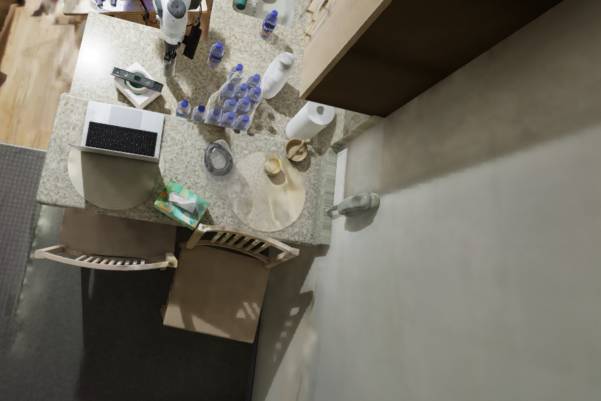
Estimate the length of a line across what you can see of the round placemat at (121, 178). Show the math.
Real size ≈ 35.9 cm
Edge pixels: (70, 177), (161, 180)
Size in the image = √((161 - 70)² + (180 - 177)²) = 91 px
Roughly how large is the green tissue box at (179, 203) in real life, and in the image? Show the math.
Real size ≈ 18.8 cm
Edge pixels: (161, 192), (201, 217)
Size in the image = √((201 - 161)² + (217 - 192)²) = 47 px
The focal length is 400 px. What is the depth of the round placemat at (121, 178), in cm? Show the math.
Depth = focal length · real size / size in the image = 400 · 35.9 / 91 = 157.8 cm
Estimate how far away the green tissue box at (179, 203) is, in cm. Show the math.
Depth = focal length · real size / size in the image = 400 · 18.8 / 47 = 160.0 cm
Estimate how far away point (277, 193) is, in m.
1.852
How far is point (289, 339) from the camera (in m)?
2.054
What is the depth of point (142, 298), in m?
2.544
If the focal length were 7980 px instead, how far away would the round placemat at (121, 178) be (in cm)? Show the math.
Depth = focal length · real size / size in the image = 7980 · 35.9 / 91 = 3148.2 cm
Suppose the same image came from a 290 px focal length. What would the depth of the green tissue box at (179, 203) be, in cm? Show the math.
Depth = focal length · real size / size in the image = 290 · 18.8 / 47 = 116.0 cm
